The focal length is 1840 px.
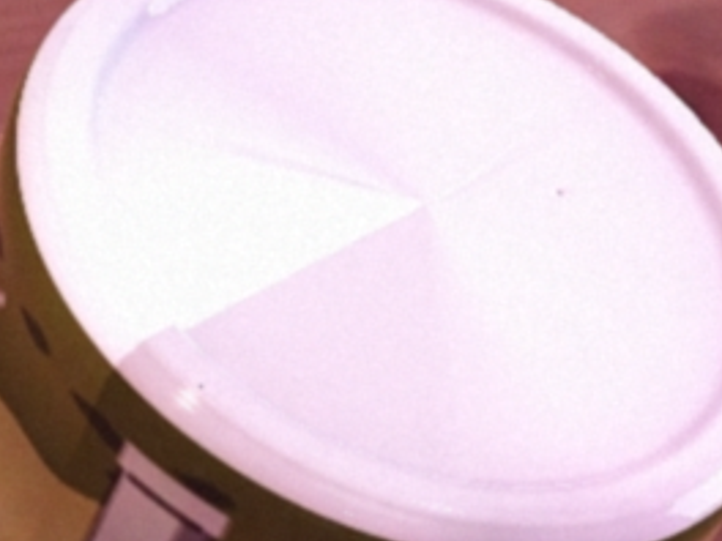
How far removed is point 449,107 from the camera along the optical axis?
0.543 feet

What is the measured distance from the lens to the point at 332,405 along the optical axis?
138 millimetres

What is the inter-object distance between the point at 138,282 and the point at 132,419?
1.0cm

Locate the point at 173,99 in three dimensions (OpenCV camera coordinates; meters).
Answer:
(-0.016, -0.014, 0.154)

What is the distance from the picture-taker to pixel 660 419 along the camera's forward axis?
5.85 inches

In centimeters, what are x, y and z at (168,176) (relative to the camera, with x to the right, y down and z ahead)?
(-1.5, -0.8, 14.8)

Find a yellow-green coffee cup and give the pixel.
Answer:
(304, 329)

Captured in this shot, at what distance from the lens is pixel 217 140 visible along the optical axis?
152 mm

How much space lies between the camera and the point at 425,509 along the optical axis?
5.20 inches

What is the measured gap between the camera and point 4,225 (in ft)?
0.470

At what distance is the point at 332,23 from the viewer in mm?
168

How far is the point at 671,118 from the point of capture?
173mm
